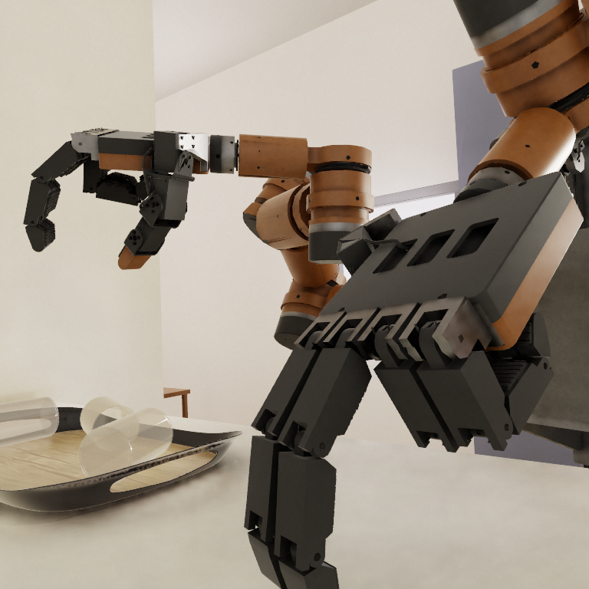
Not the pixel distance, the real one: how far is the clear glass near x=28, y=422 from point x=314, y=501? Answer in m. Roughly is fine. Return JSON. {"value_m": 0.68}
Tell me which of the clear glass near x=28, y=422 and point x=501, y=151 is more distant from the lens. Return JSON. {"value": "clear glass near x=28, y=422"}
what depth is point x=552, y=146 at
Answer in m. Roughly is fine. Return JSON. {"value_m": 0.36}
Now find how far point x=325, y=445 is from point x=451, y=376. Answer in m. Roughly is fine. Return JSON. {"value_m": 0.07}
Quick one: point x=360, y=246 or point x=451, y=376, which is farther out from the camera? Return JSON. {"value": "point x=360, y=246"}
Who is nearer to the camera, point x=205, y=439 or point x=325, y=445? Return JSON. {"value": "point x=325, y=445"}
